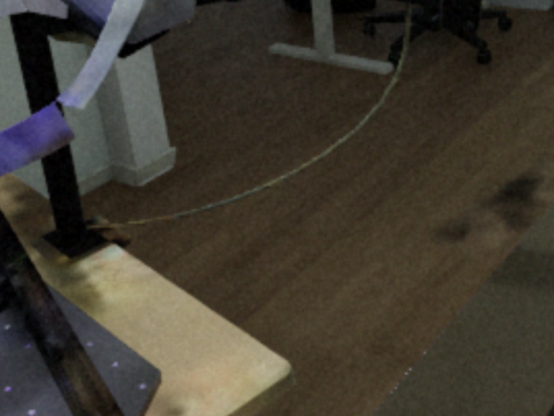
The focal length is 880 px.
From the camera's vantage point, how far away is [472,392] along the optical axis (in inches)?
22.41

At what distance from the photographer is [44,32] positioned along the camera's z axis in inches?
33.92

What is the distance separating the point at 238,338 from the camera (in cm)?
79.8

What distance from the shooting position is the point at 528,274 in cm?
67.2

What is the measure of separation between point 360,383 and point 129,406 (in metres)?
1.273

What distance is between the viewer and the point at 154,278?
0.897 meters

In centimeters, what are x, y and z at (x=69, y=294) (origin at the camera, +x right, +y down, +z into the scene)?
(-20.4, 8.4, 88.7)

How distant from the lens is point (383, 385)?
1926 mm

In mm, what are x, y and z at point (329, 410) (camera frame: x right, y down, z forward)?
(113, 426, 1881)

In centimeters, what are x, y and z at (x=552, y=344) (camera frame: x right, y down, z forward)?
(19.0, 9.4, 59.9)

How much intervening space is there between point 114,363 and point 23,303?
12.1 centimetres

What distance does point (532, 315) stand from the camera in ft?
2.062

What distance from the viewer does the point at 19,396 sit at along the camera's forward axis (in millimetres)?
750

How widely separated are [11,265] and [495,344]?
1.643 feet

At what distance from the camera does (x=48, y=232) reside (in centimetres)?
99.6
